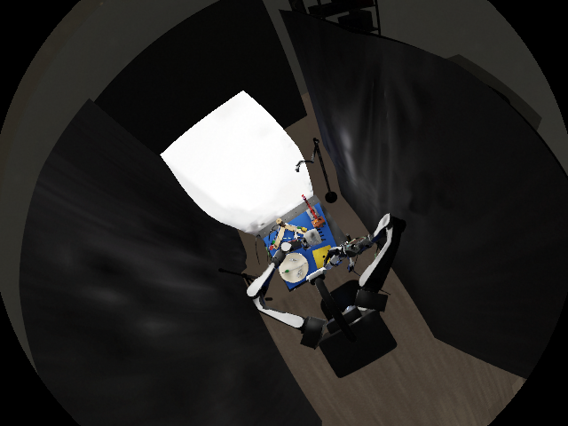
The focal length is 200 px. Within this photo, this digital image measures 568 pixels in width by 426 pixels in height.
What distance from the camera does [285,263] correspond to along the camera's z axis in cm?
132.7

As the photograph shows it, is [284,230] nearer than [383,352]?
No

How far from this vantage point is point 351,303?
154.3 cm

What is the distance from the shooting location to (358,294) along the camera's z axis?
0.76 metres

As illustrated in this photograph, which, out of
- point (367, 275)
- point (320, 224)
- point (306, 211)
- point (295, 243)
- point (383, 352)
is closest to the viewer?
point (383, 352)

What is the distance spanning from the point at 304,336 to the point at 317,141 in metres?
1.01

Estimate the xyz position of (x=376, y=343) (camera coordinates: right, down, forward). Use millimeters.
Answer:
(351, 495, 601)

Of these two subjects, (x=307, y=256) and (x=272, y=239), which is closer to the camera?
(x=307, y=256)

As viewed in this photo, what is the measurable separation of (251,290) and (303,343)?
0.35m

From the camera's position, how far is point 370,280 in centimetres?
75.9

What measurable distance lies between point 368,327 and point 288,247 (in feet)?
1.87

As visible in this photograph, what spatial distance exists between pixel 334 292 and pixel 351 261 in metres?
0.69

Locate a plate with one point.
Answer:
[283,266]

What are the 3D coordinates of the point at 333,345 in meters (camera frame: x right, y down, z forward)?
(0.190, 0.512, 0.652)

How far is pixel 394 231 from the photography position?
0.72m

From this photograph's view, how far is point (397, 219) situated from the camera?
74.5cm

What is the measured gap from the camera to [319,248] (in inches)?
51.10

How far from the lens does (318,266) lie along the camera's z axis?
1.25m
